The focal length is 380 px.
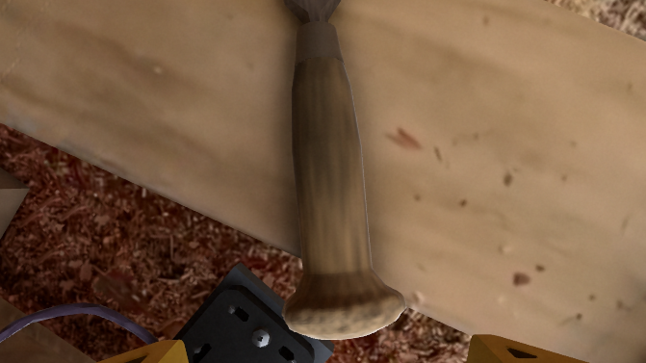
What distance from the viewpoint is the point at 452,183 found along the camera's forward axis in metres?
0.180

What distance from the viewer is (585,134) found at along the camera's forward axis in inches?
6.95

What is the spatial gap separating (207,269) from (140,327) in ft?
0.661

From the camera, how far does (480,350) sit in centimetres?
8.4

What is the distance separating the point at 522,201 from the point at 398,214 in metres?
0.059

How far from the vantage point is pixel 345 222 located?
150mm

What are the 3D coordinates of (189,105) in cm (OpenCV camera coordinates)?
(-6.7, -3.7, 19.2)

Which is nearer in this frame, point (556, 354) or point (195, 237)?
point (556, 354)

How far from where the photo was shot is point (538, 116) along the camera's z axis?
17.9cm

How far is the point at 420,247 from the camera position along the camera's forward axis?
180 millimetres

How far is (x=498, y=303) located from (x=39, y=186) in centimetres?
50.9

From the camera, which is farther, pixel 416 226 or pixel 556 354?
pixel 416 226

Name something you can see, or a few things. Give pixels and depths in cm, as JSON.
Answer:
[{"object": "wooden handled chisel", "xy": [332, 224], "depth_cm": 14.9}]

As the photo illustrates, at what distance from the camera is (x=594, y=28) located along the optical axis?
0.178m

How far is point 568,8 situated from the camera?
1.310ft

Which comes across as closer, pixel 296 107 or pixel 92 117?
pixel 296 107

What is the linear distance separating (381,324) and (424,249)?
0.176 ft

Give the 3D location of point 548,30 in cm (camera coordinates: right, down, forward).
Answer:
(10.6, -7.0, 18.0)
